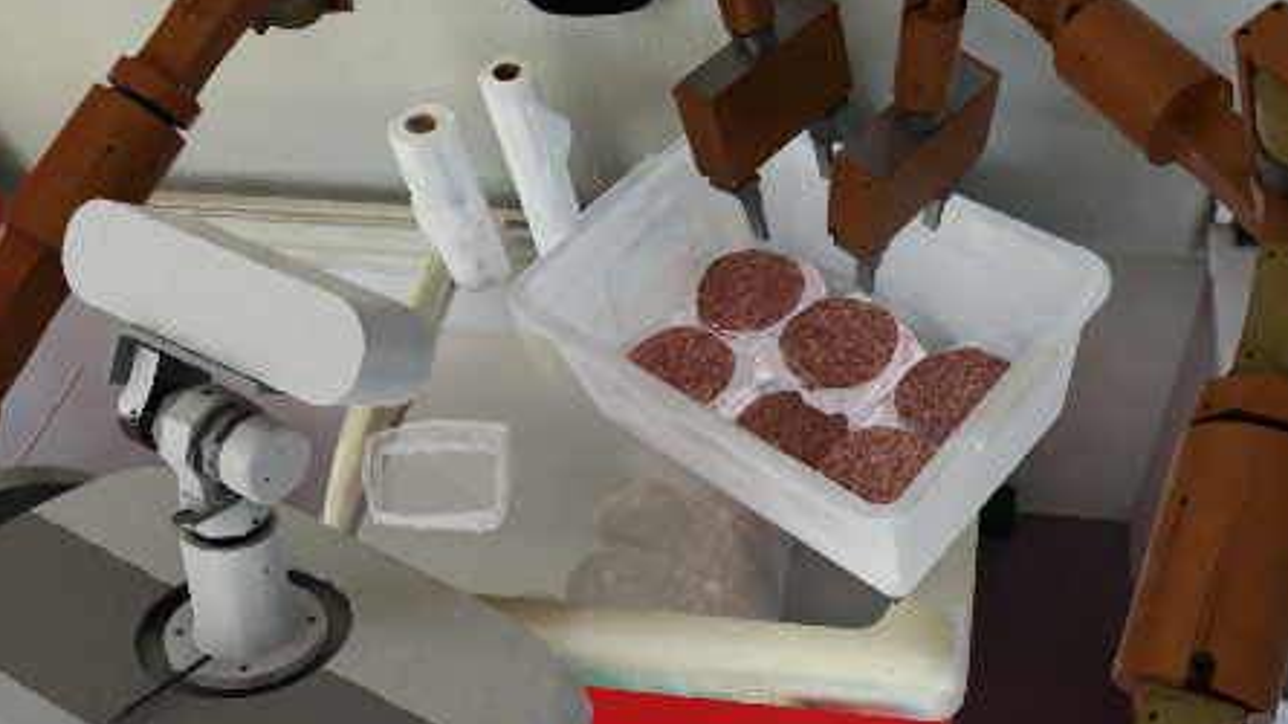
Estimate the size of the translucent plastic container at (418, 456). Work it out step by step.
True size ~ 15.2 cm
Edges: (361, 476), (515, 476)
Size in the image = 515 - 361 = 154 px
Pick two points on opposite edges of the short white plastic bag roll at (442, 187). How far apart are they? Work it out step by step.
True size ~ 21.9 cm
Edges: (410, 107), (484, 292)
Size in the image = sqrt((484 - 410)**2 + (292 - 107)**2) = 199 px
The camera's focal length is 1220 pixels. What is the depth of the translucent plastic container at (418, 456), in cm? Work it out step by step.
Distance = focal length * true size / size in the image = 1220 * 15.2 / 154 = 120.4 cm
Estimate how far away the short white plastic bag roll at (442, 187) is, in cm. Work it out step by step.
Distance = focal length * true size / size in the image = 1220 * 21.9 / 199 = 134.3 cm
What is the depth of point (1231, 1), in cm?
131.2
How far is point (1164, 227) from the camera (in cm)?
158.5
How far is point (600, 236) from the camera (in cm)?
118.6
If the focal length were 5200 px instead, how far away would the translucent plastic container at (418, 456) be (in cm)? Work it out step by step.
Distance = focal length * true size / size in the image = 5200 * 15.2 / 154 = 513.2 cm
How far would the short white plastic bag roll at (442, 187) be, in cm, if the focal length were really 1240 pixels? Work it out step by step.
Distance = focal length * true size / size in the image = 1240 * 21.9 / 199 = 136.5 cm
